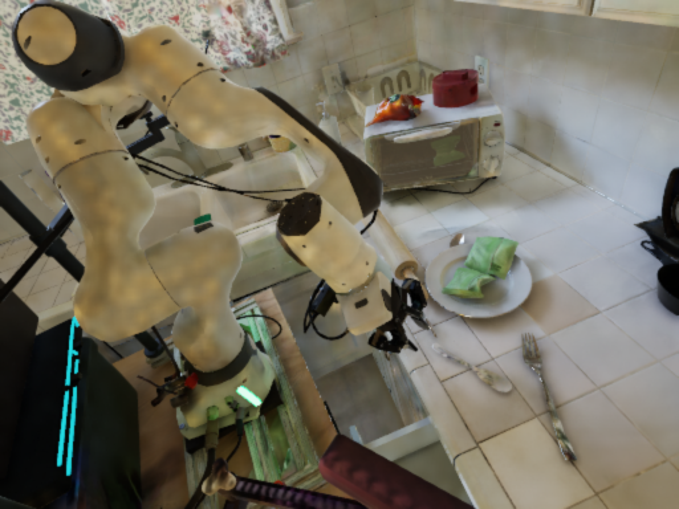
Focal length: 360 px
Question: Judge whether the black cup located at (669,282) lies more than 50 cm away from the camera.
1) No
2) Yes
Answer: 2

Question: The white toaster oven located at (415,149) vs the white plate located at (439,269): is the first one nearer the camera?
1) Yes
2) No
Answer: 2

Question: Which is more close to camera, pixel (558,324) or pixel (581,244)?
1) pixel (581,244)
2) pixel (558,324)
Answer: 2

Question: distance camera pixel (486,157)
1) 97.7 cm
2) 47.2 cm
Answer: 1

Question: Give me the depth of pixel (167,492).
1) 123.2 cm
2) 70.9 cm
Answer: 2

